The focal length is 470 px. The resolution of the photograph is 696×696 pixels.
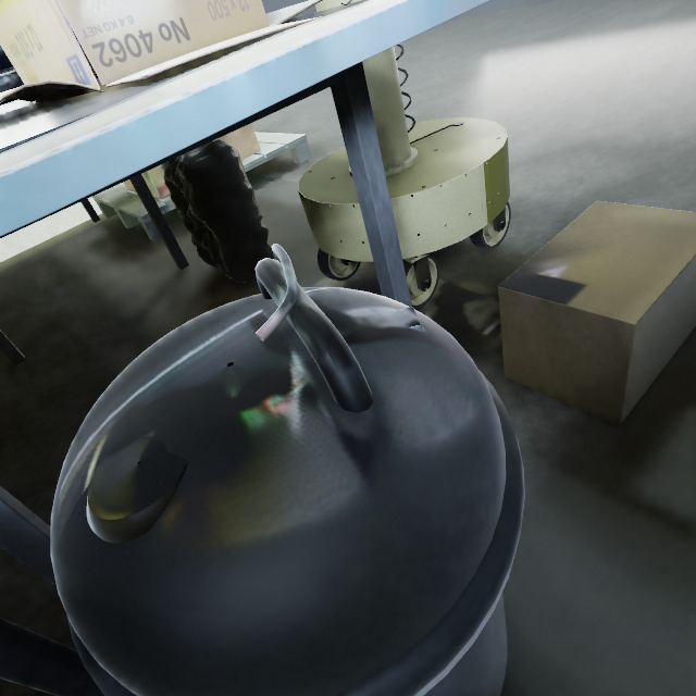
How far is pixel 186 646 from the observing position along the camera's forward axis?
250 mm

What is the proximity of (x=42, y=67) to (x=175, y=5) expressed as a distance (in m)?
0.27

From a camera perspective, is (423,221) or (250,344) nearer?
(250,344)

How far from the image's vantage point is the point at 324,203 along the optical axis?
1.17 meters

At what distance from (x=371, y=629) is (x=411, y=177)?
1.08 m

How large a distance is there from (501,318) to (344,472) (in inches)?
30.13

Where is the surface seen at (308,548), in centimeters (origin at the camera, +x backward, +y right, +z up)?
(-25.0, -2.1, -10.7)

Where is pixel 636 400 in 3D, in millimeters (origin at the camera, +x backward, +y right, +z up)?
(-910, 561, -103)

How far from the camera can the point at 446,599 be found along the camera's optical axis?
0.920ft

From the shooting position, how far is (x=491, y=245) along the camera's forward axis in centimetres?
143.1

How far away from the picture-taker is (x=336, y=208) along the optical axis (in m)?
1.16

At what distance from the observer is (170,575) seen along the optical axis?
10.02 inches

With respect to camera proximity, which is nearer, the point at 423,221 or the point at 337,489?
the point at 337,489

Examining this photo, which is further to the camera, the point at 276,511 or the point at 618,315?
the point at 618,315

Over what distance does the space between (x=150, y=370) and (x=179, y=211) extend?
57.60 inches

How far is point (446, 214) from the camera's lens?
112.6 cm

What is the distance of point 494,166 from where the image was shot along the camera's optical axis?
1152 millimetres
